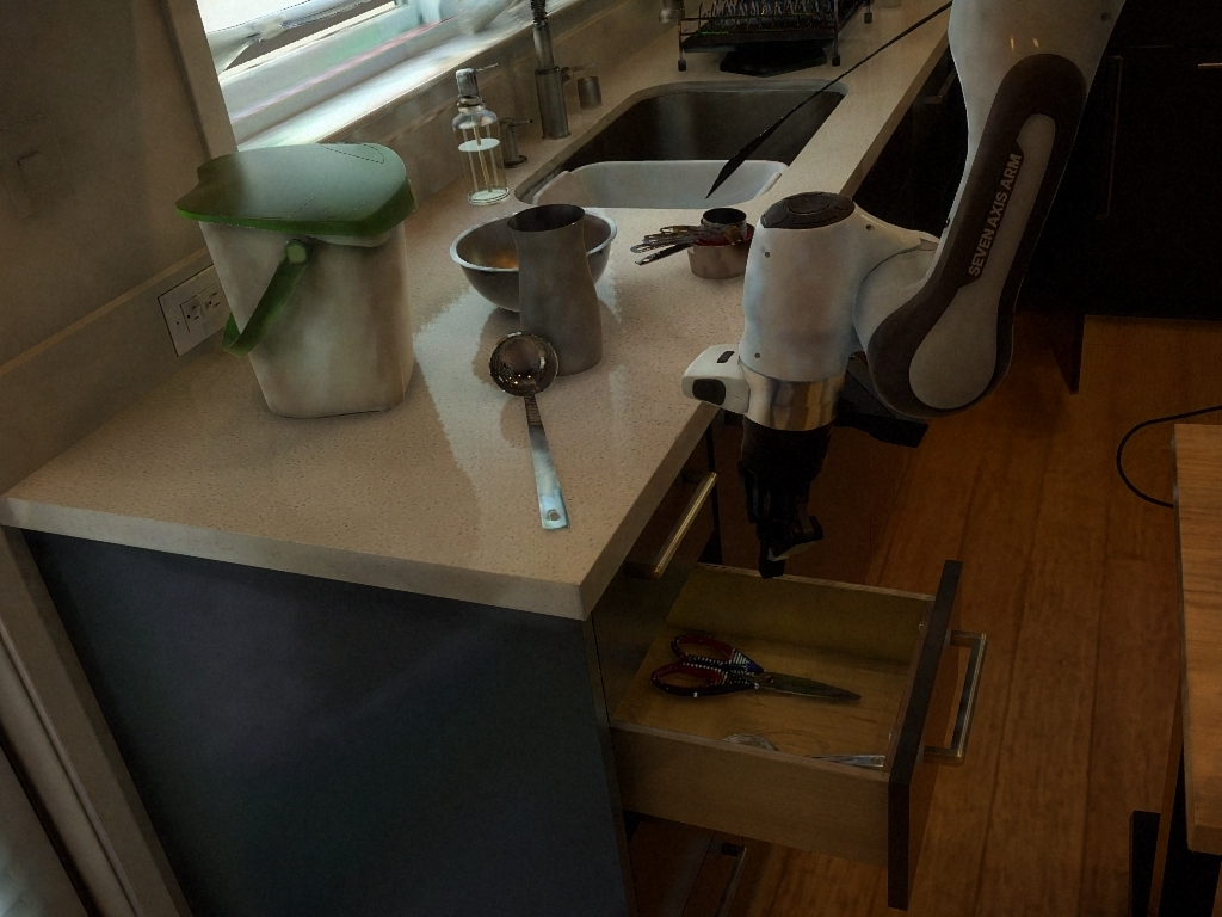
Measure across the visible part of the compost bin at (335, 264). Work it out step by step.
Physical size ≈ 29.1 cm
Edges: (291, 145), (313, 418)
Size in pixels = √((313 − 291)² + (418 − 145)²) = 274 px
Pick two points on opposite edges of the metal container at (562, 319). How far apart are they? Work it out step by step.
Physical size ≈ 17.7 cm
Edges: (544, 205), (568, 374)
Size in pixels = √((568 − 544)² + (374 − 205)²) = 171 px
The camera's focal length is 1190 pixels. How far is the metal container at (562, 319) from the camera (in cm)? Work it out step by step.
Depth = focal length × physical size / size in pixels = 1190 × 17.7 / 171 = 123.2 cm
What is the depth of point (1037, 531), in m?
2.437
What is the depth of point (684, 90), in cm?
227.0
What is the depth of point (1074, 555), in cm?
235.6
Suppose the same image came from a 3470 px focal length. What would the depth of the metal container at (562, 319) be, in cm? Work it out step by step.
Depth = focal length × physical size / size in pixels = 3470 × 17.7 / 171 = 359.2 cm
